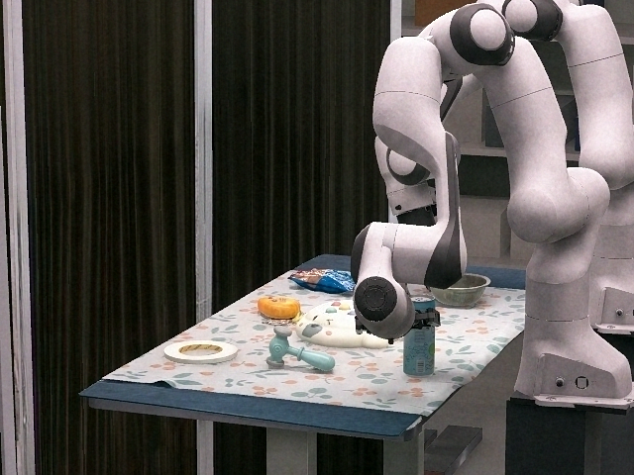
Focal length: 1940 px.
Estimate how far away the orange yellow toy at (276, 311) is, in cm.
392.9
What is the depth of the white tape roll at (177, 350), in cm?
361.4
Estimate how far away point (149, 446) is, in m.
4.473
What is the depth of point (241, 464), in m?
4.654
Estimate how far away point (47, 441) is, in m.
4.249
